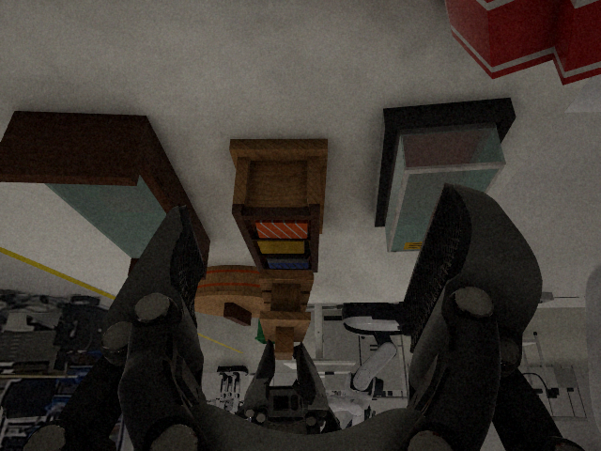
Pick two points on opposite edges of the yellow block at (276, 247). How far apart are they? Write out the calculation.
Actual size ≈ 3.9 cm
Edge pixels: (259, 247), (304, 247)
Size in pixels = 304 - 259 = 45 px
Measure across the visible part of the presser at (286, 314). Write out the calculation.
Actual size ≈ 3.6 cm
Edge pixels: (259, 314), (310, 314)
Size in pixels = 310 - 259 = 51 px
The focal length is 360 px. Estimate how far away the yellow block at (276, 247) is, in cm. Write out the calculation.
Depth = focal length × actual size / size in pixels = 360 × 3.9 / 45 = 31.2 cm
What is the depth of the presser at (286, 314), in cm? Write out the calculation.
Depth = focal length × actual size / size in pixels = 360 × 3.6 / 51 = 25.4 cm
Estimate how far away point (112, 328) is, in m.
0.088
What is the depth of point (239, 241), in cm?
45.3
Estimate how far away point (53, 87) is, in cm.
22.4
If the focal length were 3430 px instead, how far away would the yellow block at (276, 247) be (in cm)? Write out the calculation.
Depth = focal length × actual size / size in pixels = 3430 × 3.9 / 45 = 297.3 cm
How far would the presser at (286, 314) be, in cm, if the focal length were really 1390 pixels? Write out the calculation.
Depth = focal length × actual size / size in pixels = 1390 × 3.6 / 51 = 98.1 cm
